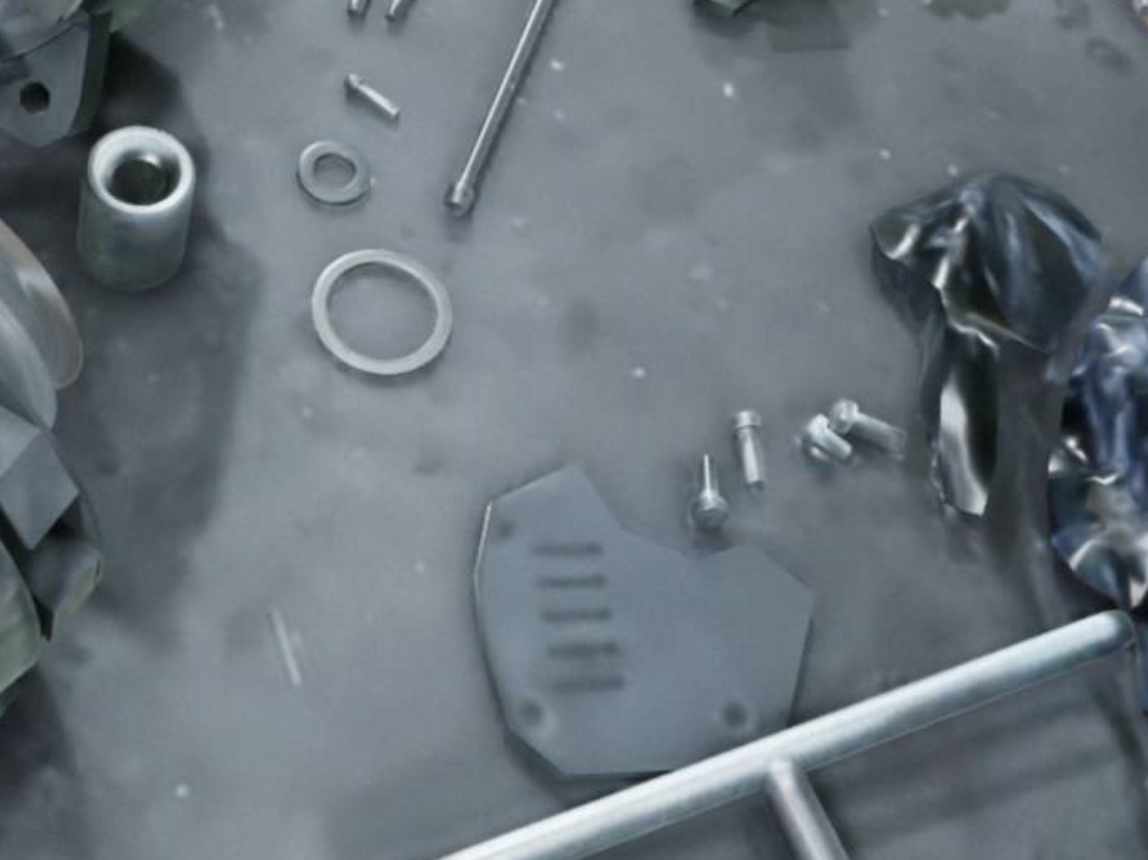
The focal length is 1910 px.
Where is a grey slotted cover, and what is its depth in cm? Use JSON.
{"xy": [563, 612], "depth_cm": 44.6}
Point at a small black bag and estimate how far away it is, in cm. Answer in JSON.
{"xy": [995, 257], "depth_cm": 51.0}
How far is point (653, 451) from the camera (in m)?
0.480
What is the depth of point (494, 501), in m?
0.459
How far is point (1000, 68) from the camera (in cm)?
57.2
